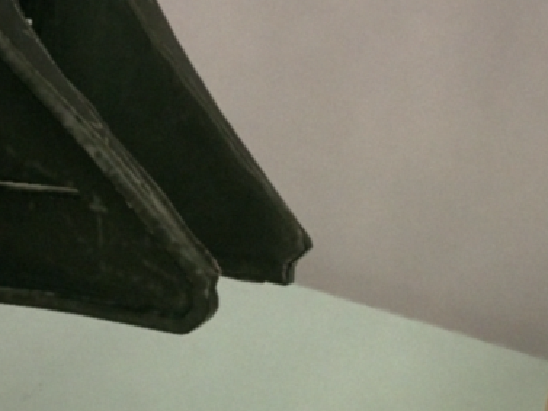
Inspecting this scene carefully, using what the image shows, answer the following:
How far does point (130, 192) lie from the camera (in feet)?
0.956

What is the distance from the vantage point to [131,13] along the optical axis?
35.2cm

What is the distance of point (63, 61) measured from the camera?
36.1 centimetres

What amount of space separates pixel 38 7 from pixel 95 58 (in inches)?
0.82

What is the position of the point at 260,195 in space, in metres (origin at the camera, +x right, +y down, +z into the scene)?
(-0.003, -0.002, 0.347)

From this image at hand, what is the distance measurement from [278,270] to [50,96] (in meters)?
0.083

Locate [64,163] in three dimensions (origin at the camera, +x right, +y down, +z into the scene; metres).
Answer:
(-0.042, -0.008, 0.298)

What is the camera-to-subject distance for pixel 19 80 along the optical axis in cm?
28.9

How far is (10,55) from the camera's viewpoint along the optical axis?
28.7 cm

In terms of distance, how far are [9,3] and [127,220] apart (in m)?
0.049

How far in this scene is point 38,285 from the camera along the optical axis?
0.301 meters

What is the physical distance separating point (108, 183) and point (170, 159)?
59 mm

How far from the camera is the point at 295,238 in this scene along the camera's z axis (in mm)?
345

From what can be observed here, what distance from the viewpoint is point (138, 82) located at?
354 mm

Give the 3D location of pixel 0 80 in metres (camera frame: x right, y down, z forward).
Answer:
(-0.055, -0.025, 0.299)

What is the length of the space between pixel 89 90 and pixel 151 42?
21 mm

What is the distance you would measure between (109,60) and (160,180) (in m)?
0.031

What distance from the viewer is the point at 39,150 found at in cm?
29.9
